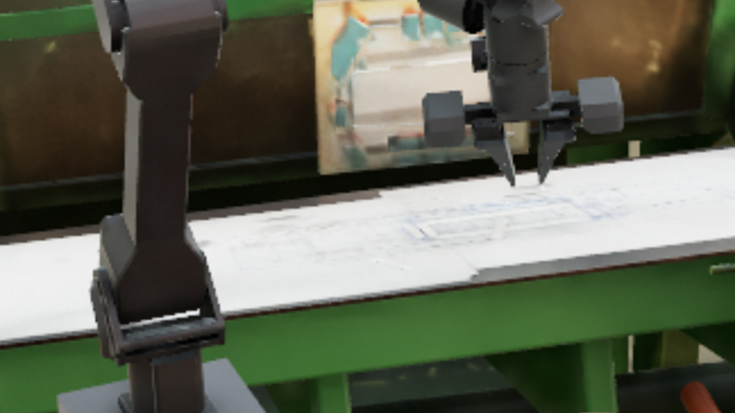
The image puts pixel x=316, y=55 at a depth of 2.94 m.
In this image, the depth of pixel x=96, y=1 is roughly 1.80 m.
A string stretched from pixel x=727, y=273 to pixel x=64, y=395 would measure 0.63 m.
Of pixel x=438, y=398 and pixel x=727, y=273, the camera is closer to pixel x=727, y=273.
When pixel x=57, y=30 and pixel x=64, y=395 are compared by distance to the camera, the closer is pixel x=64, y=395.
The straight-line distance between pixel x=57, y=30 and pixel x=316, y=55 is 0.29 m.
